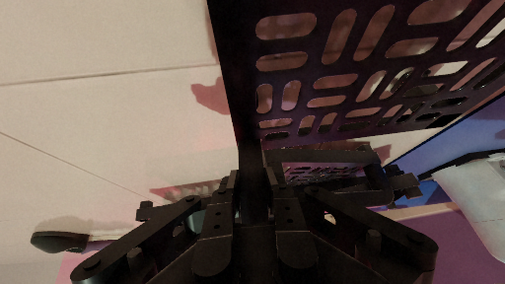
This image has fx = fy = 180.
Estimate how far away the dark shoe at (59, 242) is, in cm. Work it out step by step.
Actual size ≈ 8.0 cm
Endpoints: (59, 231), (59, 252)
Size in the image = 252 − 231 = 21 px
Distance = focal length × actual size ÷ size in the image = 180 × 8.0 ÷ 21 = 68.6 cm
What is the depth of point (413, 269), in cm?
6.4
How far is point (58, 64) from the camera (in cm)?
14.3
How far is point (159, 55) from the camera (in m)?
0.147
